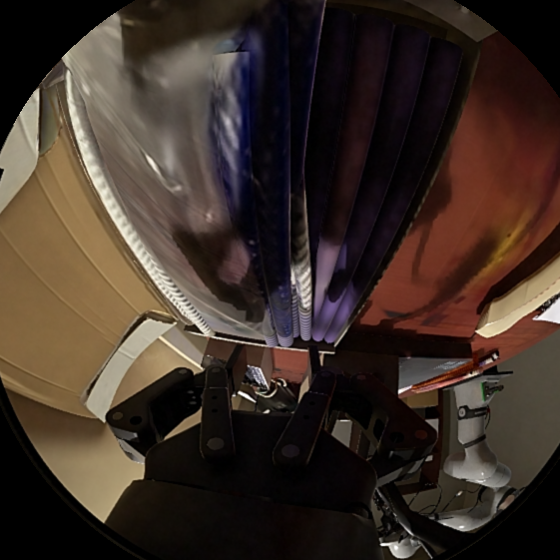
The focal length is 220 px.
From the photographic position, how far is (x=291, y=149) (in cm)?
7.0

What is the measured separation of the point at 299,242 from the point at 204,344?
1.679ft

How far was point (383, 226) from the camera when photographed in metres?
0.107

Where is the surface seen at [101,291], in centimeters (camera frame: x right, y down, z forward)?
(-16.5, 1.1, 15.8)

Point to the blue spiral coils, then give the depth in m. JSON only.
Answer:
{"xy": [268, 234], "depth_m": 0.098}

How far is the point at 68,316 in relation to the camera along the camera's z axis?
13.1 centimetres

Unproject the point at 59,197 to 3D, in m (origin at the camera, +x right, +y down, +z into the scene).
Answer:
(-0.152, -0.055, 0.089)

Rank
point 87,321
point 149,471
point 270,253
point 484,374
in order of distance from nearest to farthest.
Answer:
1. point 149,471
2. point 270,253
3. point 87,321
4. point 484,374

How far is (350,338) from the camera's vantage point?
0.271 metres

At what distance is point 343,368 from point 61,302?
1.005 ft

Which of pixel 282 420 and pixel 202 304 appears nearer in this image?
pixel 282 420

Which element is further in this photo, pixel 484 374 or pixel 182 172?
pixel 484 374

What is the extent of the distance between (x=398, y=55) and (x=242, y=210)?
0.089 m

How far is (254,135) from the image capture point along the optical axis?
61mm

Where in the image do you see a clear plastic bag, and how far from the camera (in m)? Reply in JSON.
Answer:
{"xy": [172, 172], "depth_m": 0.065}

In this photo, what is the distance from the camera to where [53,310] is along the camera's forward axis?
0.378ft

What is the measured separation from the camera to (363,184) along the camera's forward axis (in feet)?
0.305

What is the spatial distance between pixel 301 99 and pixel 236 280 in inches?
3.88

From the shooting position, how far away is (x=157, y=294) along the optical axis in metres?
0.215
